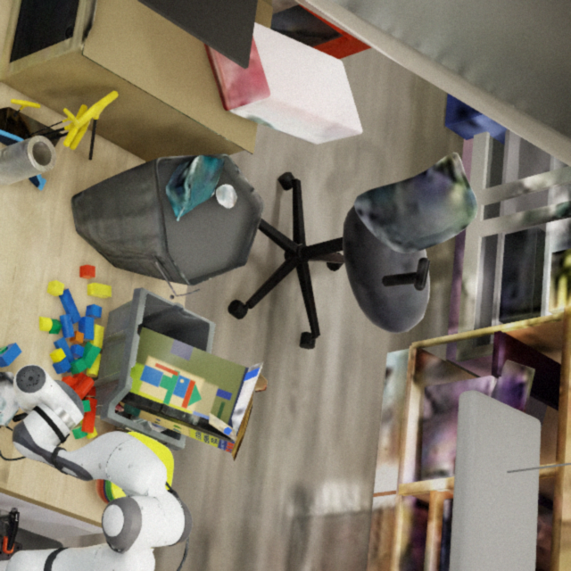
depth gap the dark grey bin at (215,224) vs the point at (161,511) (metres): 0.82
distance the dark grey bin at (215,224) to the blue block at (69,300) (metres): 0.43
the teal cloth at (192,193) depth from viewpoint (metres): 4.45
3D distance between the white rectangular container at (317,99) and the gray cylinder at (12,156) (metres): 0.83
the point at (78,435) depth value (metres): 4.44
